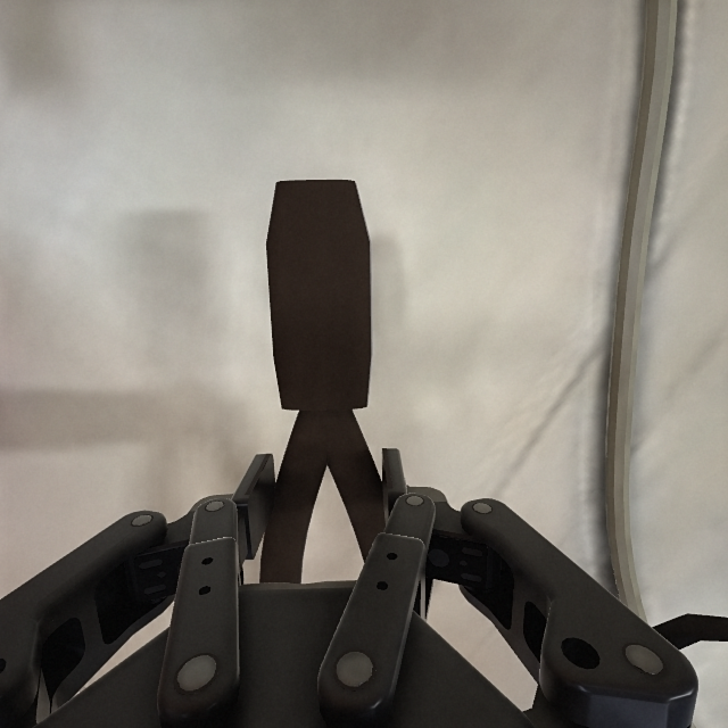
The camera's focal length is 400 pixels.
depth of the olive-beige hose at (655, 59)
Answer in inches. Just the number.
7
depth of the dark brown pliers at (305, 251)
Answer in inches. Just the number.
5
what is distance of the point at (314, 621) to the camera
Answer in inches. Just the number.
3
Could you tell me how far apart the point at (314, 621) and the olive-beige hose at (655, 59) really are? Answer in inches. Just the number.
11
